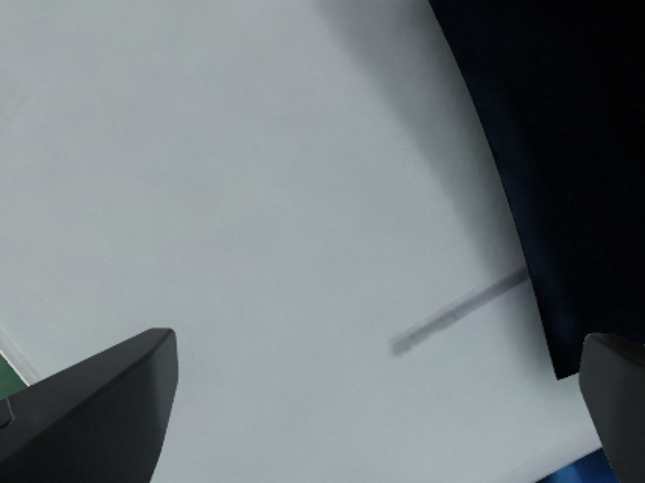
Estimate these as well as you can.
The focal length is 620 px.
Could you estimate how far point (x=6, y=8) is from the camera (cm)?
Depth: 15.4 cm.
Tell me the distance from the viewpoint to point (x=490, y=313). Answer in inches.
It's 6.5 in away.
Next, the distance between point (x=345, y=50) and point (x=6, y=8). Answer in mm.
I'd say 85 mm.
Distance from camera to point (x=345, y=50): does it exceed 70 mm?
Yes.
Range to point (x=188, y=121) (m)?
0.157 m from the camera.
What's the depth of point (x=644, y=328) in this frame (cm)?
15.2 cm, roughly.
